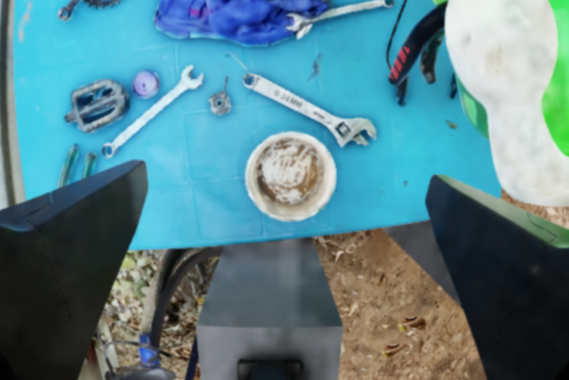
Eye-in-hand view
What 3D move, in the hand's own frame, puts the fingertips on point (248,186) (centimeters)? left: 4cm, down: 17cm, forward: 30cm
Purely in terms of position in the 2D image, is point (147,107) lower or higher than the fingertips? higher
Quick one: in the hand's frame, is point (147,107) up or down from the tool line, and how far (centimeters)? down: 9cm
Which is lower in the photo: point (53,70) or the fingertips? the fingertips
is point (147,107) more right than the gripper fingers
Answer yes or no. no
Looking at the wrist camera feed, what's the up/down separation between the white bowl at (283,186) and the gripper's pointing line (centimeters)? down: 19cm
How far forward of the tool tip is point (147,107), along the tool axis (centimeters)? 38cm
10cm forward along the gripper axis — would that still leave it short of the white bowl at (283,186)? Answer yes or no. yes
